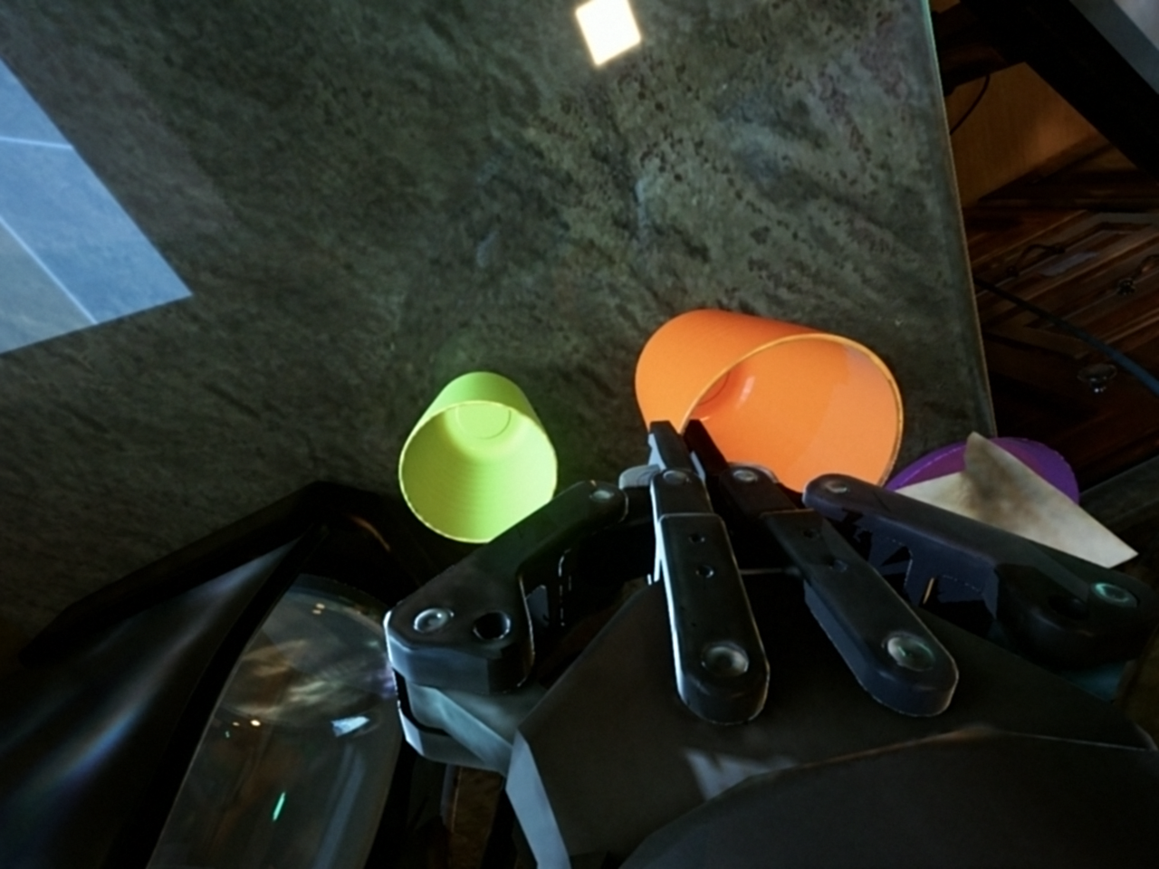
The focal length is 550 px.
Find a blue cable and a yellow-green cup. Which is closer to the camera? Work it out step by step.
Blue cable: pixel (1139, 374), depth: about 51.9 cm
Yellow-green cup: pixel (506, 448), depth: about 34.8 cm
Comparison: 34.8 < 51.9
Closer: yellow-green cup
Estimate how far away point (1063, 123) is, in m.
1.233
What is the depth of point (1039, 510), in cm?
42.2
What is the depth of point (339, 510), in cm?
31.6
